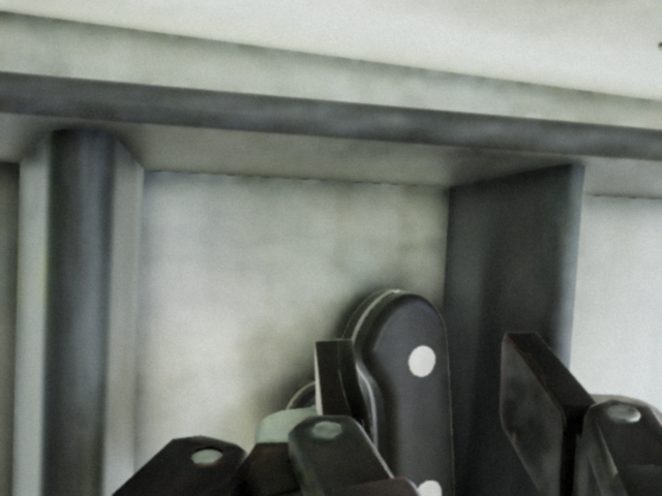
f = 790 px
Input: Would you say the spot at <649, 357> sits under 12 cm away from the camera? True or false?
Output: False.
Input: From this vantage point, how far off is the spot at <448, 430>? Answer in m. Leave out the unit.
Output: 0.196
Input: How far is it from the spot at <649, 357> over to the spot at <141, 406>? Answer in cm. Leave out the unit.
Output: 14.4
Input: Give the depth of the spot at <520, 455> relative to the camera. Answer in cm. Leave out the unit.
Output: 15.7
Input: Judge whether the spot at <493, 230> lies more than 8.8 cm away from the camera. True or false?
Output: True.
